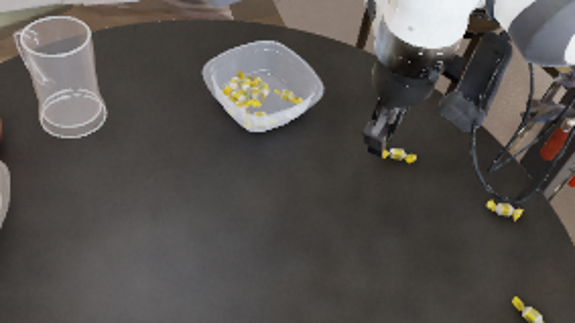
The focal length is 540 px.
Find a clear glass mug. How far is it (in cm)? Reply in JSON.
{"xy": [76, 102], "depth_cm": 78.2}
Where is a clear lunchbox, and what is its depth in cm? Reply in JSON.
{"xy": [281, 61], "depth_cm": 93.7}
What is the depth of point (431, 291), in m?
0.733
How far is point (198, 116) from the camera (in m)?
0.883
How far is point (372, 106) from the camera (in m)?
0.940
